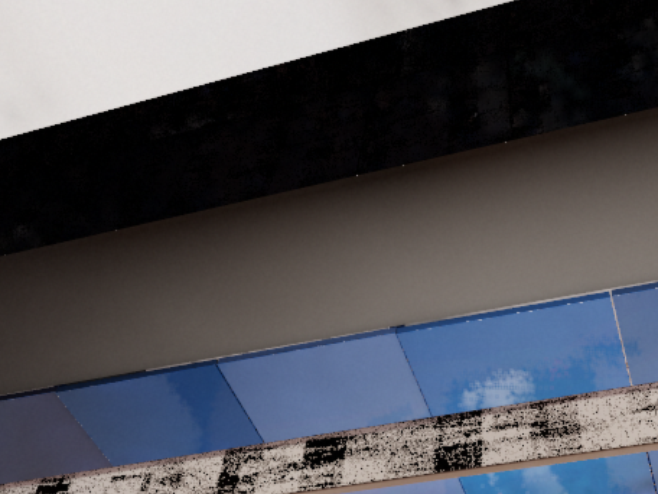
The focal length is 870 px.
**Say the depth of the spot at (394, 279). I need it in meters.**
1.82

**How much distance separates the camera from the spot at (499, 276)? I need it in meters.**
1.78

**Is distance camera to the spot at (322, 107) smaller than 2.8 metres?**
yes

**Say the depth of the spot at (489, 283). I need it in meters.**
1.79

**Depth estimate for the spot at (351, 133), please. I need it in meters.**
2.03

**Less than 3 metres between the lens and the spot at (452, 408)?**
yes

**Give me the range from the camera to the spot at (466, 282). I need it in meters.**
1.80

